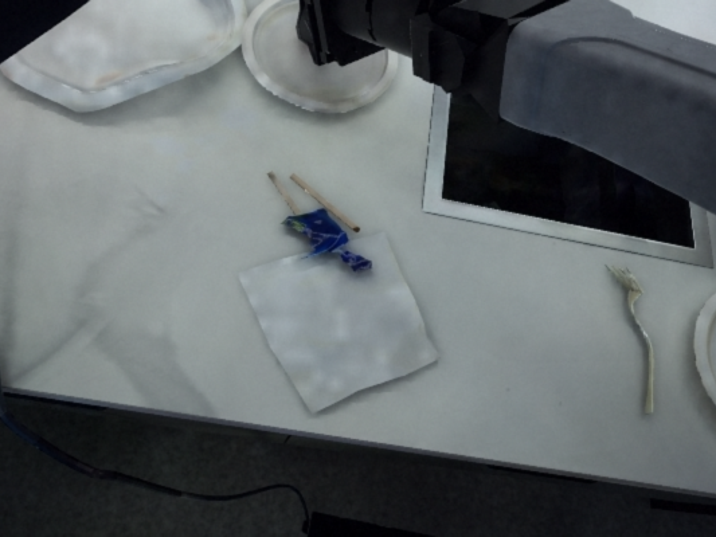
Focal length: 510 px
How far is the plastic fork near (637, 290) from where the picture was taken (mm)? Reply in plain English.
458 mm, roughly.
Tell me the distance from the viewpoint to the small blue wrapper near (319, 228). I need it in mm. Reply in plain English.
436 mm or so.
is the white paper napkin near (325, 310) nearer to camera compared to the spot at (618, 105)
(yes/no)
no
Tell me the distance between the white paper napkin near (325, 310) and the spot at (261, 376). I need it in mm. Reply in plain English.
Straight line: 72 mm.
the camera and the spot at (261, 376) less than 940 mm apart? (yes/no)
yes
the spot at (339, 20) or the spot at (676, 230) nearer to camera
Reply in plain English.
The spot at (339, 20) is nearer the lens.
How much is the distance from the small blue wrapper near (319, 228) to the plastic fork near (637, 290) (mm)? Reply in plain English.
Estimated: 286 mm.
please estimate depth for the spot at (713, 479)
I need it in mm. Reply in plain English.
Depth: 423 mm.
